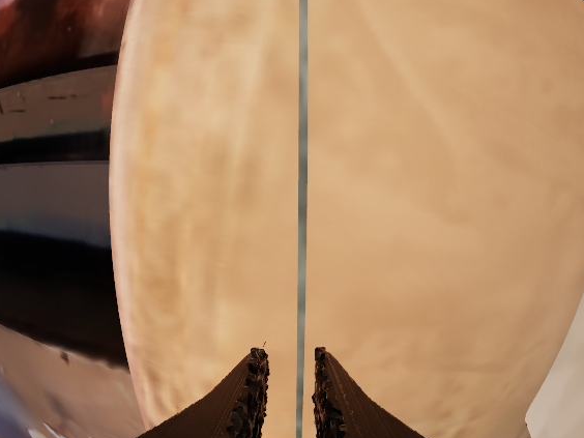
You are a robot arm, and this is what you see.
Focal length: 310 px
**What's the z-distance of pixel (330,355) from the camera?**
84 millimetres

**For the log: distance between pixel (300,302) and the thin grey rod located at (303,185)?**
36 millimetres

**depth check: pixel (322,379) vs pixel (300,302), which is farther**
pixel (300,302)

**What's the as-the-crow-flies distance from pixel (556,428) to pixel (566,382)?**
22 millimetres

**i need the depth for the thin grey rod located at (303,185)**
85 millimetres

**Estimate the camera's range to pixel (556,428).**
80 millimetres

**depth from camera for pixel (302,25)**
76 millimetres

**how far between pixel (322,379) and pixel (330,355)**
14 millimetres

